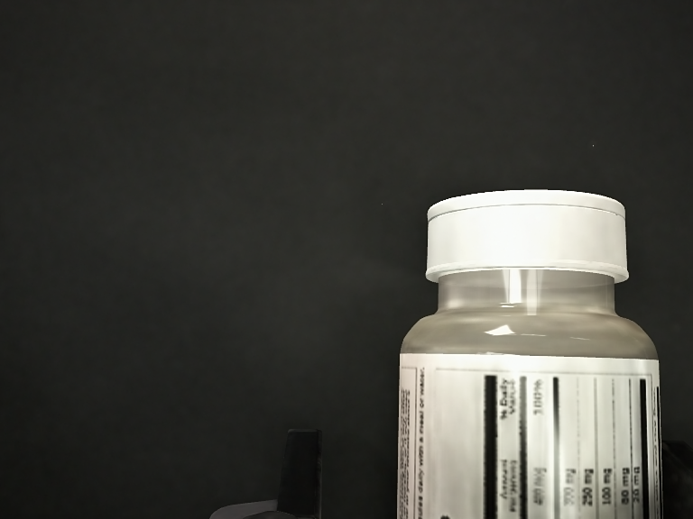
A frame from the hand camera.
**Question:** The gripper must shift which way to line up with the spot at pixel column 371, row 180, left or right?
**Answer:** left

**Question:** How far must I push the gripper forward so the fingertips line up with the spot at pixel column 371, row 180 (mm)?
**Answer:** around 28 millimetres

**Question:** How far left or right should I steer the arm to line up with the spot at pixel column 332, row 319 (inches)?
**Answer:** 1.2 inches to the left

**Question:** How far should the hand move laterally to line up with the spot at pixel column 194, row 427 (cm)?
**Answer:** 6.3 centimetres to the left

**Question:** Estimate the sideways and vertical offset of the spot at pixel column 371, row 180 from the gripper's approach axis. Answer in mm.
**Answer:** 22 millimetres to the left and 60 millimetres up

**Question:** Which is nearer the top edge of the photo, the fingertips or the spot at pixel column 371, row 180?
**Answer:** the spot at pixel column 371, row 180

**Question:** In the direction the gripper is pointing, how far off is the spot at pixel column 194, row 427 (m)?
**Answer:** around 0.010 metres

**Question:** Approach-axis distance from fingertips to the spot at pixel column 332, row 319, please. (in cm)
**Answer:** around 1.8 centimetres

